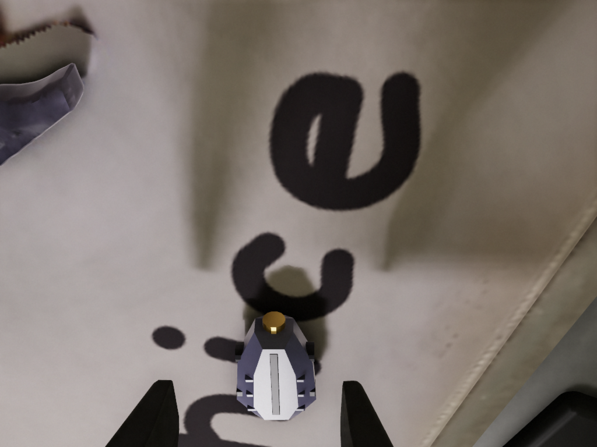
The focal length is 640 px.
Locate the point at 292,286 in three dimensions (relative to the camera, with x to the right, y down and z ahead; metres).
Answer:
(-0.001, 0.013, 0.135)

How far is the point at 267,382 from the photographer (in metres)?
0.14

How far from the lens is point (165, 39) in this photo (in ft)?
0.34

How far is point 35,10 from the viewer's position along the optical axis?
101mm

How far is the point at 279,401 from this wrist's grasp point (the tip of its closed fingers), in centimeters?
1.4

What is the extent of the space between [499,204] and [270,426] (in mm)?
83

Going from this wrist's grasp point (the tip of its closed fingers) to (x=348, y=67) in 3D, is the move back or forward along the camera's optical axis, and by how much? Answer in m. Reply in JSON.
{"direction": "back", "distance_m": 0.020}

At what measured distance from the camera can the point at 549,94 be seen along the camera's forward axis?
0.358 feet

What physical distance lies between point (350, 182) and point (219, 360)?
0.06m

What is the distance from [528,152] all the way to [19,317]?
11.2 cm

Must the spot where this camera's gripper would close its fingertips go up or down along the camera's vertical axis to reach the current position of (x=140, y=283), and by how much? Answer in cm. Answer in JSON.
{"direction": "up", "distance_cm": 2.2}

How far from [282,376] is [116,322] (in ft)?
0.13

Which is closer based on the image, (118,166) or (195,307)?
(118,166)

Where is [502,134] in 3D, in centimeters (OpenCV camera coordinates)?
(3.6, -1.6, 11.4)

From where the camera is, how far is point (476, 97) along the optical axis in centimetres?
10.9

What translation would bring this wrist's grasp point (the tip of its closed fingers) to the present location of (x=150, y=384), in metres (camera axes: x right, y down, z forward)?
(-0.028, 0.004, 0.027)

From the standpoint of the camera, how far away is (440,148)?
11.5 cm

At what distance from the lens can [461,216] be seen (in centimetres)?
12.4

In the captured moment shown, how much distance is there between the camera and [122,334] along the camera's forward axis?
5.65 inches

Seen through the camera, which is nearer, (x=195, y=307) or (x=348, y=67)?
(x=348, y=67)

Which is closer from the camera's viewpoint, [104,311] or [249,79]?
[249,79]

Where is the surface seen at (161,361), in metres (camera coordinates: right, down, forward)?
(-0.032, 0.032, 0.149)

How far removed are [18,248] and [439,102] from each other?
0.287 feet

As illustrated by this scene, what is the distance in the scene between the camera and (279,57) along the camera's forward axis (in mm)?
105
